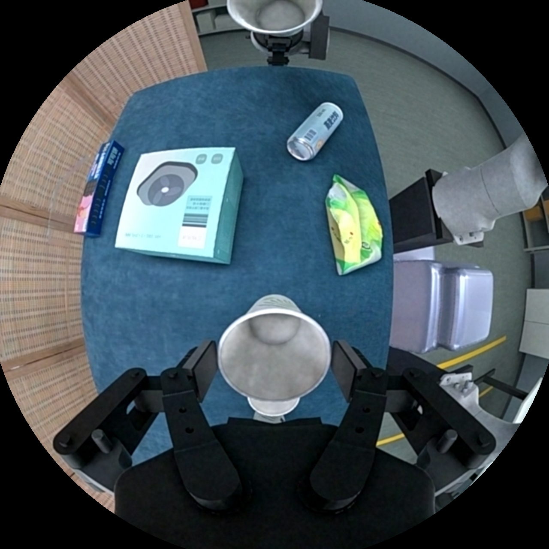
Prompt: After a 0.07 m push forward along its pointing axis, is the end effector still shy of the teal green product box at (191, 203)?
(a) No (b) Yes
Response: b

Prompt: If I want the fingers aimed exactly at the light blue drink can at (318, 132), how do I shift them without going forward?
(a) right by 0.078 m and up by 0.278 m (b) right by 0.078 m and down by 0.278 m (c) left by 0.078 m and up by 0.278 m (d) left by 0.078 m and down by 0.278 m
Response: a

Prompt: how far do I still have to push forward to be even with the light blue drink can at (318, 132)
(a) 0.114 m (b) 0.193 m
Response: b

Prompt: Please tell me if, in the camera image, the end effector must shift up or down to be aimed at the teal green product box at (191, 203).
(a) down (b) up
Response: b

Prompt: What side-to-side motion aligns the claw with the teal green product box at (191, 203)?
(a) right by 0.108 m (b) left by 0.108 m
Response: b

